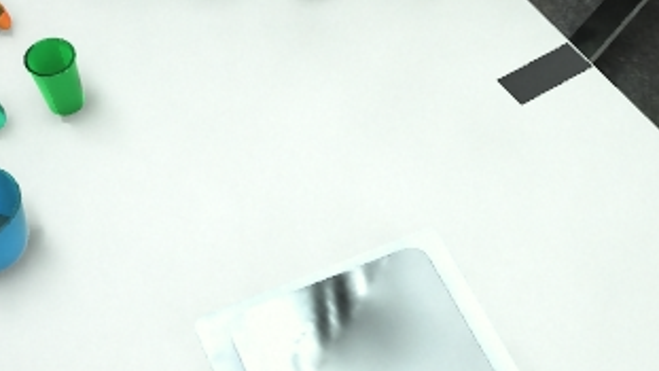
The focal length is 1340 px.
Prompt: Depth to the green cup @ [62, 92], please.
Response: The green cup @ [62, 92] sits about 160 centimeters away.

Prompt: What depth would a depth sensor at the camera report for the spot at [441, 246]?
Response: The camera is 124 centimeters from the spot at [441, 246].

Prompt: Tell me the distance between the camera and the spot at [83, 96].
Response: Somewhere near 164 centimeters.

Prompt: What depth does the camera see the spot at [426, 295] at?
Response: Somewhere near 119 centimeters.

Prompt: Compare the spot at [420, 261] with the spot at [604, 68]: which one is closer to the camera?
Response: The spot at [420, 261], by the look of it.

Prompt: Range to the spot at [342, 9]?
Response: Maybe 171 centimeters.

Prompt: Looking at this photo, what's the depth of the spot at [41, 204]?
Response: Close to 156 centimeters.

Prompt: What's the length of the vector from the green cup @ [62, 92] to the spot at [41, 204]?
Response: Roughly 14 centimeters.

